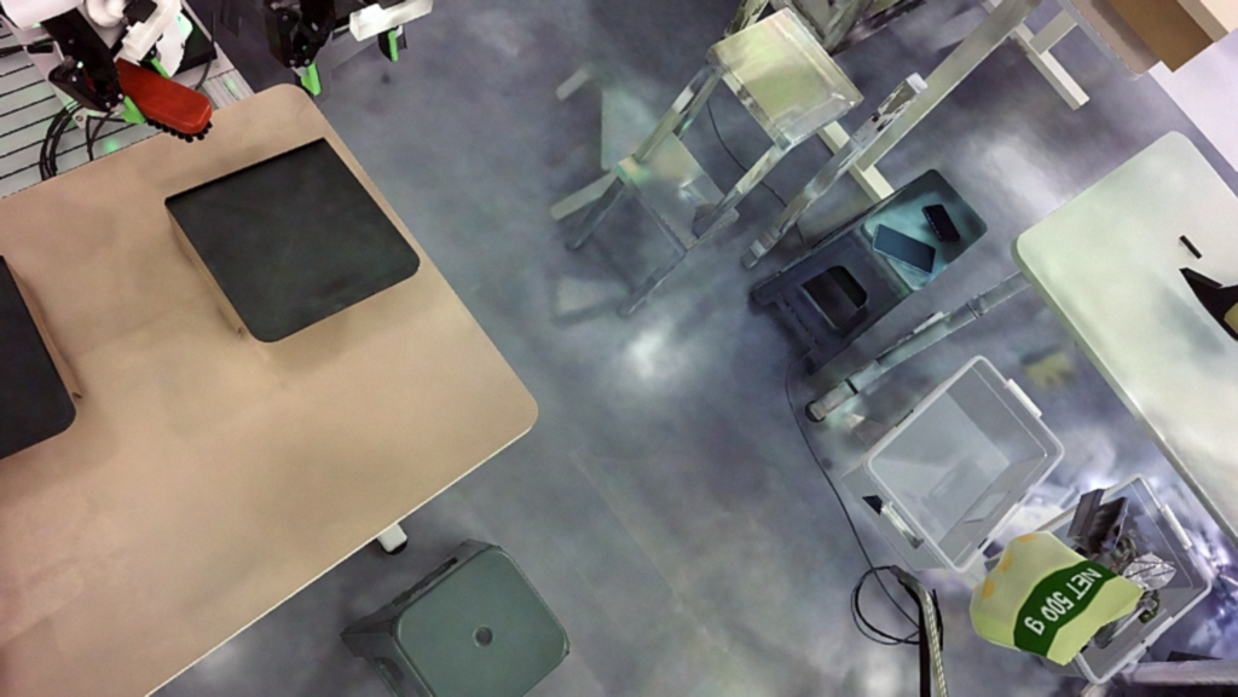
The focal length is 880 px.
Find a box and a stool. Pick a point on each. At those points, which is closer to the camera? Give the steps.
Box: at (910, 484), depth ≈ 236.0 cm
Stool: at (874, 286), depth ≈ 209.0 cm
Comparison: 209.0 < 236.0
Closer: stool
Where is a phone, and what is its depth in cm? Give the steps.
Location: (914, 252)
Edges: (874, 235), (933, 262)
Size in the image = sqrt((933 - 874)^2 + (262 - 235)^2) = 65 px
True size ≈ 15.6 cm
Depth = focal length * true size / size in the image = 880 * 15.6 / 65 = 211.2 cm
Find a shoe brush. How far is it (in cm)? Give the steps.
Location: (174, 113)
Edges: (149, 125), (170, 79)
Size in the image = sqrt((170 - 149)^2 + (125 - 79)^2) = 51 px
True size ≈ 5.9 cm
Depth = focal length * true size / size in the image = 880 * 5.9 / 51 = 101.8 cm
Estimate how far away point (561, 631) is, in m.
1.519
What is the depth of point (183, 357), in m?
1.067
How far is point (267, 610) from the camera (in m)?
1.001
